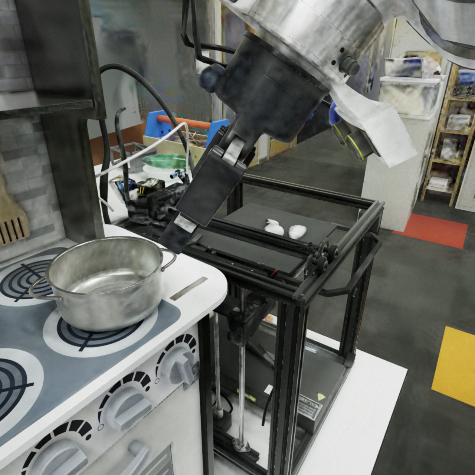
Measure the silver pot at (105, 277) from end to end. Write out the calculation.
Actual size ~ 12.6 cm
Opposite edges: (53, 258), (158, 304)
Apparent size = sqrt((158 - 53)**2 + (304 - 258)**2) = 115 px
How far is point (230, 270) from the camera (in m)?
0.58
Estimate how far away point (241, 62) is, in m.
0.27
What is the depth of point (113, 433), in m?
0.39
